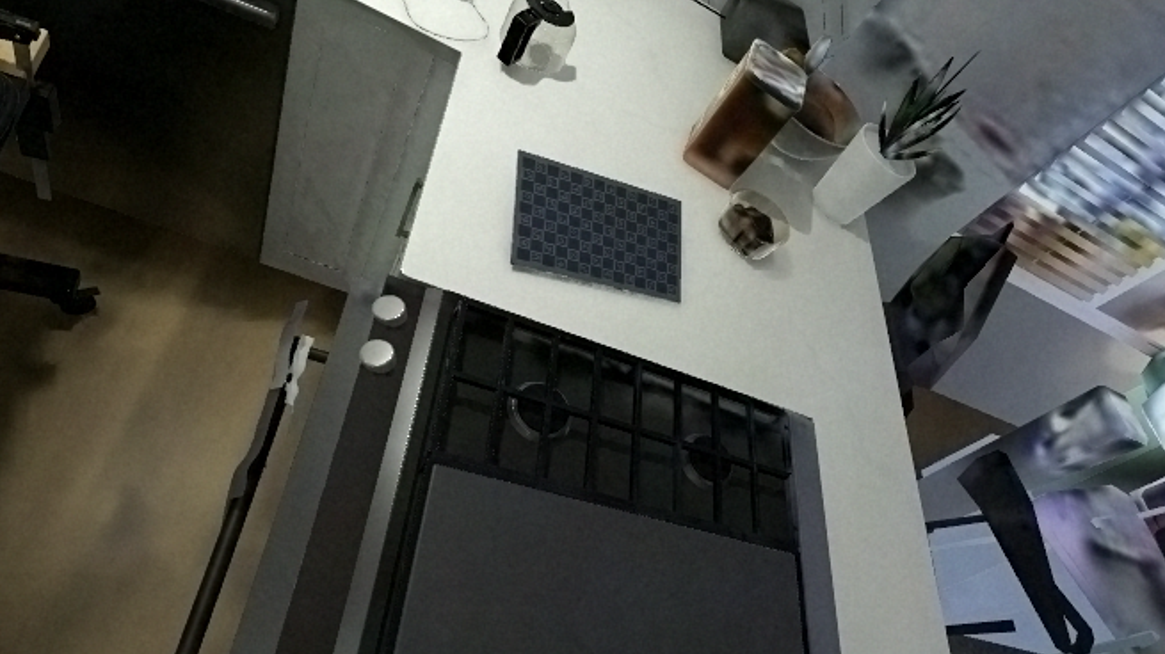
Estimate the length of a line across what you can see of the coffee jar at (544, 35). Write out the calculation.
True size ≈ 12.2 cm
Edges: (505, 19), (571, 46)
Size in the image = √((571 − 505)² + (46 − 19)²) = 71 px
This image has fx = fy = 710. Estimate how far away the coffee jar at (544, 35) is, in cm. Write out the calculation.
Distance = focal length × true size ÷ size in the image = 710 × 12.2 ÷ 71 = 122.0 cm
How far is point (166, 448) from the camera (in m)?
1.548
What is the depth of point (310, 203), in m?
1.558
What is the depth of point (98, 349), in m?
1.574
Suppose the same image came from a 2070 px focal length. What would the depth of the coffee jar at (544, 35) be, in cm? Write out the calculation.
Distance = focal length × true size ÷ size in the image = 2070 × 12.2 ÷ 71 = 355.7 cm
